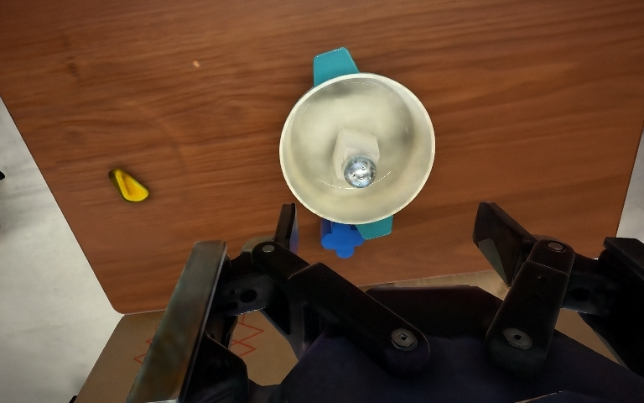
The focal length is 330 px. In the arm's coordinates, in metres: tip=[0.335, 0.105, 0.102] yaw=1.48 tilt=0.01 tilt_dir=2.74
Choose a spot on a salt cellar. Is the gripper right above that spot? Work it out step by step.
Salt cellar: pixel (356, 146)
Spot straight below the gripper: (363, 160)
Error right in the picture: about -0.002 m
Error up in the picture: about 0.005 m
Picture right, in the arm's axes = (cos(yaw), sin(yaw)) = (cos(1.48), sin(1.48)) = (0.091, 0.996)
Picture up, in the arm's axes = (-sin(yaw), cos(yaw)) = (-0.996, 0.091)
Move = error right * picture right + error up * picture up = -0.002 * (0.091, 0.996) + 0.005 * (-0.996, 0.091) = (-0.005, -0.002) m
New position = tip + move = (0.335, 0.105) + (-0.005, -0.002) = (0.330, 0.103) m
Distance to move = sqrt((-0.005)^2 + (-0.002)^2) = 0.005 m
Lined up (within 0.02 m)? 0.005 < 0.02, so yes
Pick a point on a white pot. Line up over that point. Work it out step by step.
White pot: pixel (396, 116)
Spot straight below the gripper: (363, 160)
Error right in the picture: about 0.038 m
Error up in the picture: about 0.020 m
Picture right, in the arm's axes = (cos(yaw), sin(yaw)) = (cos(1.48), sin(1.48)) = (0.091, 0.996)
Picture up, in the arm's axes = (-sin(yaw), cos(yaw)) = (-0.996, 0.091)
Move = error right * picture right + error up * picture up = 0.038 * (0.091, 0.996) + 0.020 * (-0.996, 0.091) = (-0.016, 0.040) m
New position = tip + move = (0.335, 0.105) + (-0.016, 0.040) = (0.319, 0.145) m
Distance to move = sqrt((-0.016)^2 + 0.040^2) = 0.043 m
Already lined up (within 0.02 m)? 0.043 >= 0.02, so no
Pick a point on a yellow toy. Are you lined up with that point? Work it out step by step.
Yellow toy: pixel (124, 189)
Spot straight below the gripper: (363, 160)
Error right in the picture: about -0.230 m
Error up in the picture: about -0.049 m
Picture right, in the arm's axes = (cos(yaw), sin(yaw)) = (cos(1.48), sin(1.48)) = (0.091, 0.996)
Picture up, in the arm's axes = (-sin(yaw), cos(yaw)) = (-0.996, 0.091)
Move = error right * picture right + error up * picture up = -0.230 * (0.091, 0.996) + (-0.049) * (-0.996, 0.091) = (0.028, -0.234) m
New position = tip + move = (0.335, 0.105) + (0.028, -0.234) = (0.363, -0.129) m
Distance to move = sqrt(0.028^2 + (-0.234)^2) = 0.236 m
Lined up (within 0.02 m)? 0.236 >= 0.02, so no
